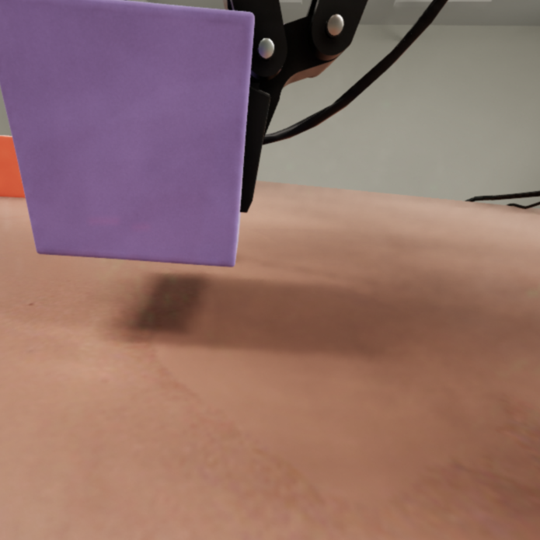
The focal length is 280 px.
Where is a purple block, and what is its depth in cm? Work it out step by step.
Pixel: (85, 123)
Opposite edges: (8, 120), (245, 137)
Size in the image = √((245 − 8)² + (137 − 120)²) = 238 px
Real size ≈ 5.9 cm
Depth = focal length × real size / size in the image = 280 × 5.9 / 238 = 6.9 cm
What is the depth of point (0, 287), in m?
0.13
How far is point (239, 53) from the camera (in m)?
0.06
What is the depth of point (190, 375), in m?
0.09
